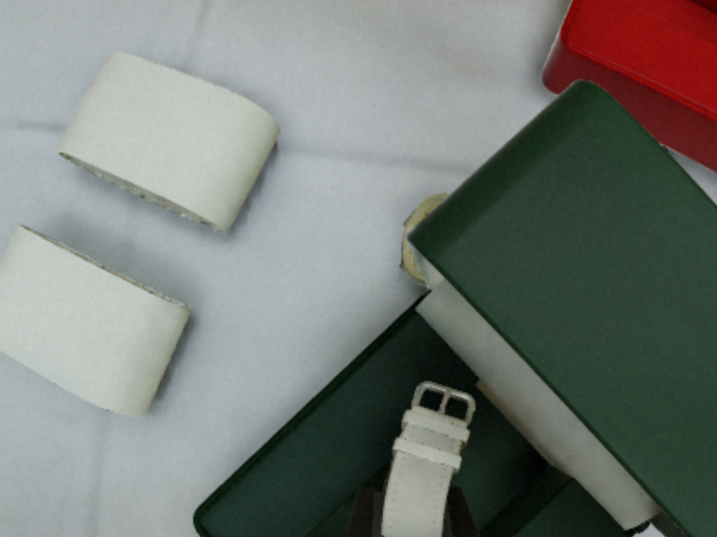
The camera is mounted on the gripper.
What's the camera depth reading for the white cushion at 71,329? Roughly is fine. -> approximately 8 inches
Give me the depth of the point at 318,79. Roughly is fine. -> approximately 10 inches
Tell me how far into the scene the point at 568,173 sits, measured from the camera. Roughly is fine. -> approximately 3 inches
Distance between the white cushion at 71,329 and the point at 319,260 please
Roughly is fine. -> approximately 4 inches
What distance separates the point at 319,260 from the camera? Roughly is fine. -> approximately 9 inches
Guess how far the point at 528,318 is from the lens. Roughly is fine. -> approximately 3 inches
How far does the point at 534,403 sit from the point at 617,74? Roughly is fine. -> approximately 5 inches
